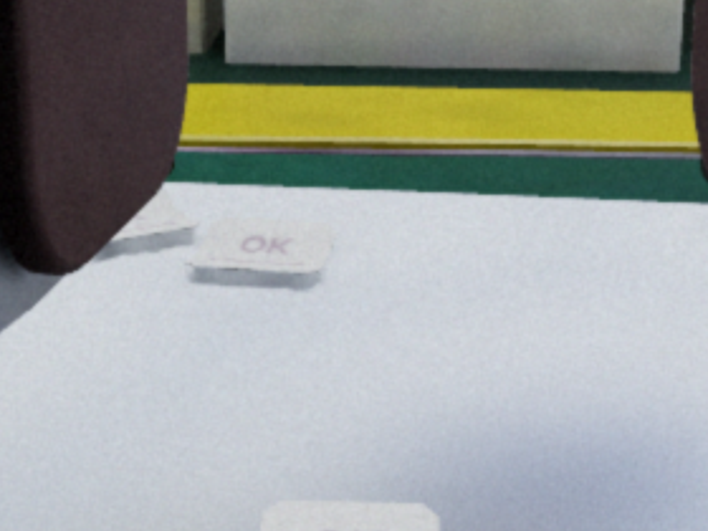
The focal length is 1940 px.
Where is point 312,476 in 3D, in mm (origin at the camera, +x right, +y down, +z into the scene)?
(-5, 26, 241)

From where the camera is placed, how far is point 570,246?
1.015 feet

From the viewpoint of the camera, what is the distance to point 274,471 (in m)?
0.243

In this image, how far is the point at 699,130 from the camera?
0.460 ft

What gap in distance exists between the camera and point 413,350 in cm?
27.4

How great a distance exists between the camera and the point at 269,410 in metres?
0.258

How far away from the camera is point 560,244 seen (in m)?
0.310

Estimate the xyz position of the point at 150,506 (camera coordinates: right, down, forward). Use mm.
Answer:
(-24, 29, 235)

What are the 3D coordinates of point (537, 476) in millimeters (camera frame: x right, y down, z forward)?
(23, 26, 241)

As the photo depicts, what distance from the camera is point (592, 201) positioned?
328 mm

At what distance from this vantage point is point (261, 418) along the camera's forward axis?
10.07 inches

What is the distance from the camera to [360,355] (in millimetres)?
273
